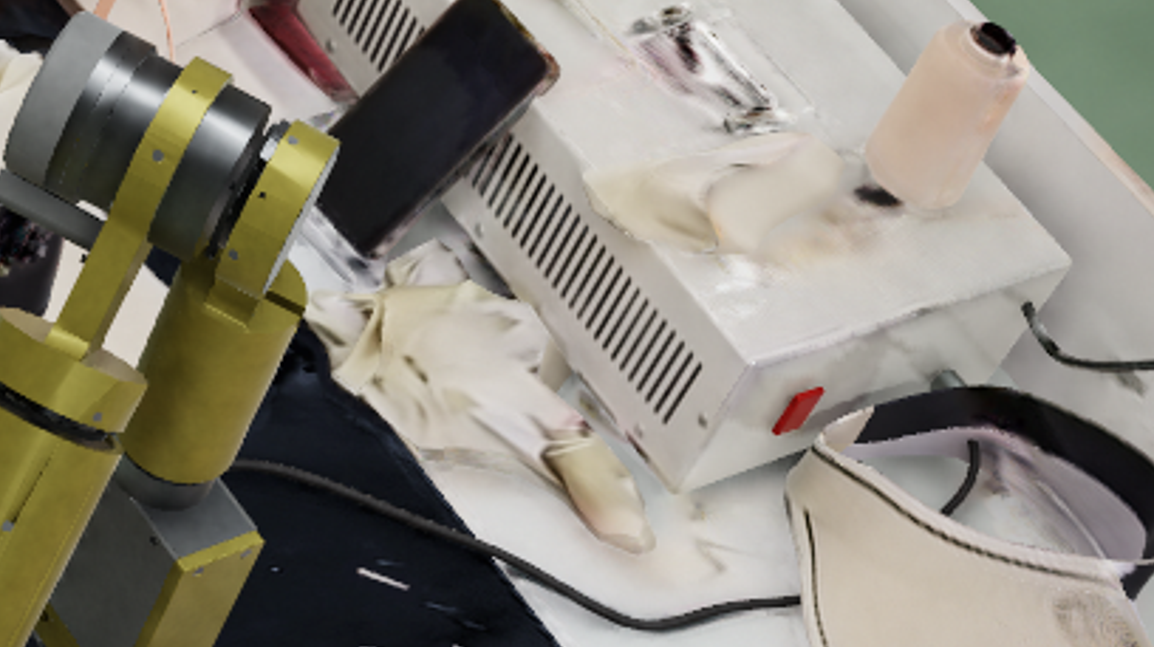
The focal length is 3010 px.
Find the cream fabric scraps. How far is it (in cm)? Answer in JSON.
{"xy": [456, 368], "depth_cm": 161.9}
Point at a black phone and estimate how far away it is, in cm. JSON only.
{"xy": [405, 162], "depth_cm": 168.0}
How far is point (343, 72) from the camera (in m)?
1.776
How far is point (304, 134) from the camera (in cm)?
103.8
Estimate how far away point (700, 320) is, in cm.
158.6
